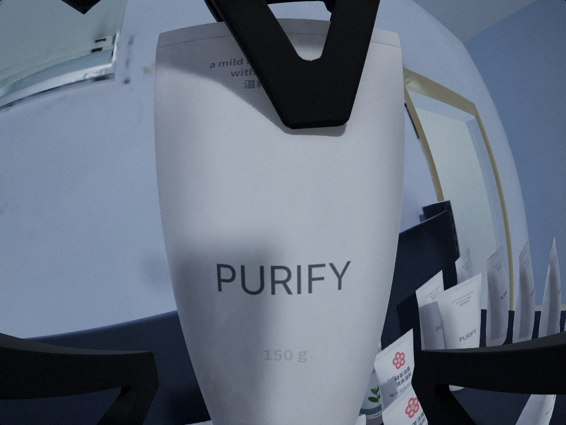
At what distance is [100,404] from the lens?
0.452 feet

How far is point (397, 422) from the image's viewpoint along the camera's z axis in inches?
4.43

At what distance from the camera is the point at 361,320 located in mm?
53

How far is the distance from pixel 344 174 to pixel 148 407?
9.0 cm

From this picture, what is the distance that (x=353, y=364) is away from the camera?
53 mm

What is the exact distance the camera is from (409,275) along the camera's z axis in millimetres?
339

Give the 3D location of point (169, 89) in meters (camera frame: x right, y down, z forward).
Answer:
(-0.031, -0.034, 0.056)

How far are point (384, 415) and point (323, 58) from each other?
0.19 metres

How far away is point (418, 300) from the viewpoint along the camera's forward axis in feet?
0.89

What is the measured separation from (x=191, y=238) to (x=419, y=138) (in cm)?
67.5

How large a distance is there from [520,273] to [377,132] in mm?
363

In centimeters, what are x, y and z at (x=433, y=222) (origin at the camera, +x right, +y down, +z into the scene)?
(27.9, 1.9, 39.2)

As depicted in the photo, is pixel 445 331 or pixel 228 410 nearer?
pixel 228 410

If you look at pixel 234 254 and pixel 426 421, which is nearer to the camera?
pixel 234 254

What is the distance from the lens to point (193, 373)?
19.0 cm

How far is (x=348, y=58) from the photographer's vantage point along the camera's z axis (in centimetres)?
4.5

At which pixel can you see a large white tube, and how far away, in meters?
(524, 331), 0.207 meters

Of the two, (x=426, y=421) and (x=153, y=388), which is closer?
(x=153, y=388)
